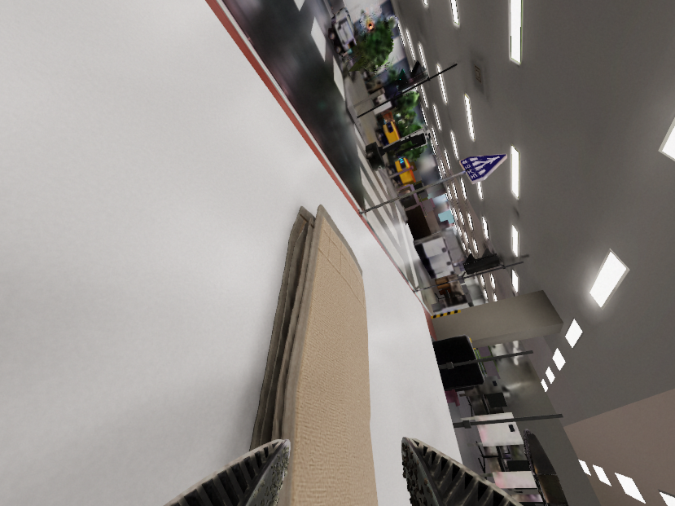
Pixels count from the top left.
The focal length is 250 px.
In the tool frame, point (x=301, y=234) is offset from the fingertips by 5.2 cm left, 7.7 cm up and 19.0 cm forward.
Compared with the jaws, point (x=227, y=420) is off to the left.
I need to move sideways to line up with point (x=204, y=421), and the move is 7.8 cm left.
The axial distance from the jaws to point (x=227, y=420) is 5.7 cm.
In the gripper's forward direction, the gap from the tips to point (x=204, y=421) measures 4.6 cm.
